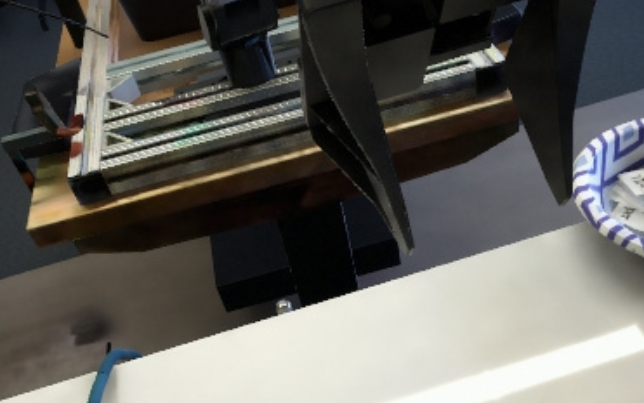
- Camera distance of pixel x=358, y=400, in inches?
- Around 16.4 inches
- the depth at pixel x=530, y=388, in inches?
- Around 15.9 inches
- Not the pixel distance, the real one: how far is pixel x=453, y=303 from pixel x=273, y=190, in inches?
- Around 14.9 inches
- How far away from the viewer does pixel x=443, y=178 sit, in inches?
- Around 73.9 inches
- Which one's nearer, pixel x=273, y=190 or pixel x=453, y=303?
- Pixel x=453, y=303
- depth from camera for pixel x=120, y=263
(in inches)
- Around 72.5 inches
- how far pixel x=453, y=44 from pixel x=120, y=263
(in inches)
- Around 64.7 inches
